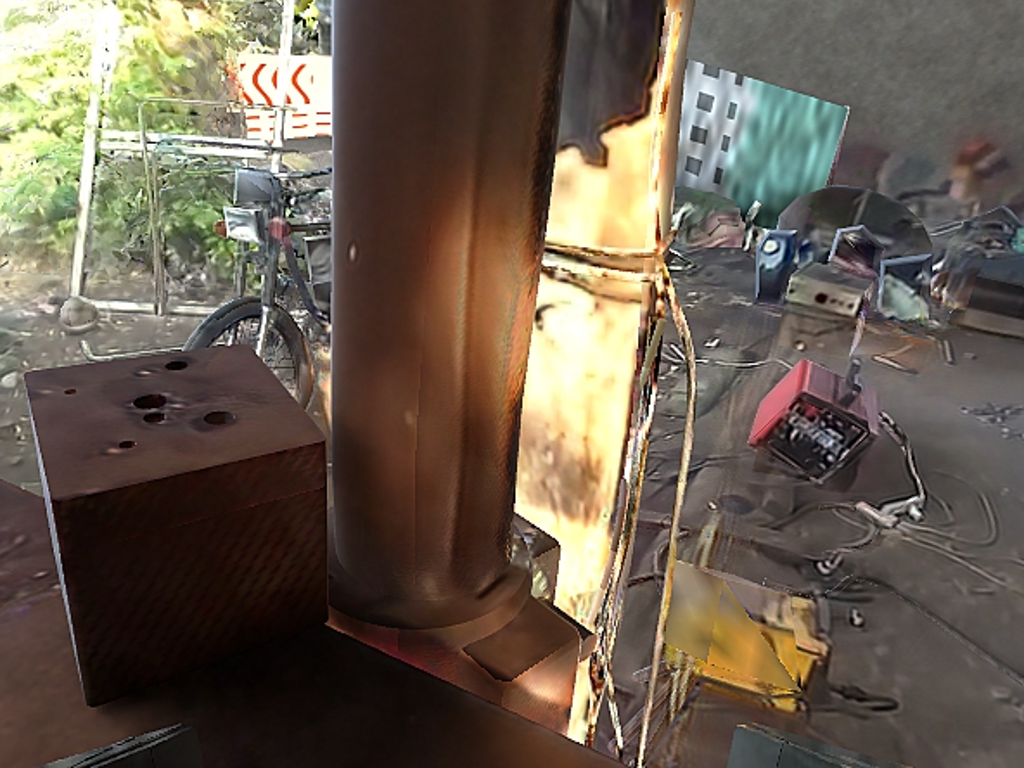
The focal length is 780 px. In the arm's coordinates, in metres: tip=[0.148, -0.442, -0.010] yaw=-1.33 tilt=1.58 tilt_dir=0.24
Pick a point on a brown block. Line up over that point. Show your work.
Brown block: pixel (166, 448)
Going straight down, the gripper lands: below the image
Error right in the image ≈ -0.074 m
Error up in the image ≈ 0.075 m
Image right, in the arm's axes = (cos(yaw), sin(yaw)) = (cos(-1.33), sin(-1.33)) = (0.238, -0.971)
Image up, in the arm's axes = (-sin(yaw), cos(yaw)) = (0.971, 0.238)
Move = error right × image right + error up × image up = -0.074 × (0.238, -0.971) + 0.075 × (0.971, 0.238) = (0.055, 0.090) m
Target = tip + move = (0.148, -0.442) + (0.055, 0.090) = (0.203, -0.352) m
Distance to move = √(0.055² + 0.090²) = 0.105 m
Lined up before moving (within 0.02 m)? 0.105 ≥ 0.02, so no
